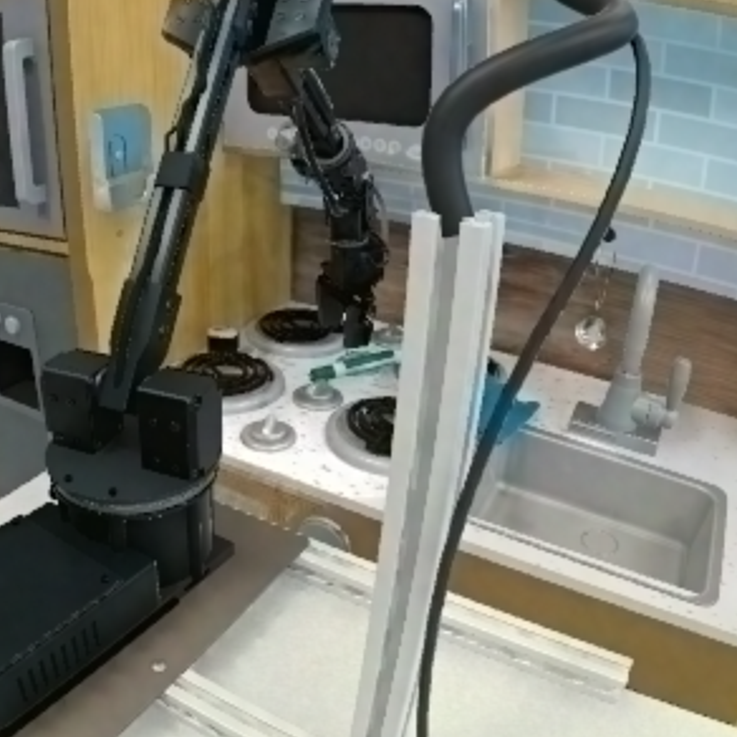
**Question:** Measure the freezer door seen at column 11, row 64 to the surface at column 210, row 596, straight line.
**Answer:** 505 millimetres

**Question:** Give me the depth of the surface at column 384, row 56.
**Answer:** 692 millimetres

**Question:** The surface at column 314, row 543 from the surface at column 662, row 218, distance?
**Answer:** 434 millimetres

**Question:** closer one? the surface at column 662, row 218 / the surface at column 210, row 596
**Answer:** The surface at column 210, row 596

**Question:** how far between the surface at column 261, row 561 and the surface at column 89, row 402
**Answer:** 143 millimetres

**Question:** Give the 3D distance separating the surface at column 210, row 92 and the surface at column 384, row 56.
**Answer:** 363 millimetres

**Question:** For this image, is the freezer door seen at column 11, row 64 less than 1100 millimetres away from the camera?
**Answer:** Yes

